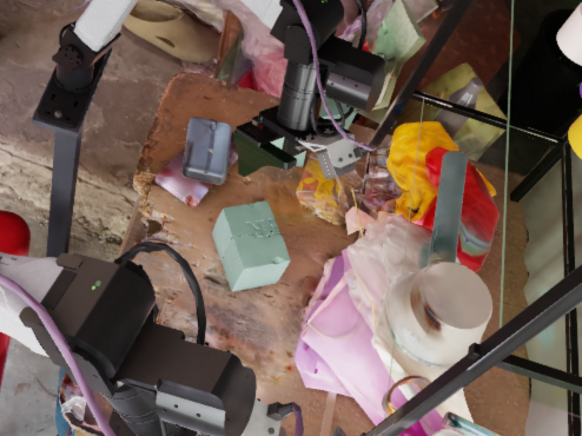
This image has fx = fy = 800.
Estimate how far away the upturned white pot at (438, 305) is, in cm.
103.2
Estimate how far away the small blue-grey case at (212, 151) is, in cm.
133.3
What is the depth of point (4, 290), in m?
0.595
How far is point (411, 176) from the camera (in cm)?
129.8
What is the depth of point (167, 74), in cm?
225.4
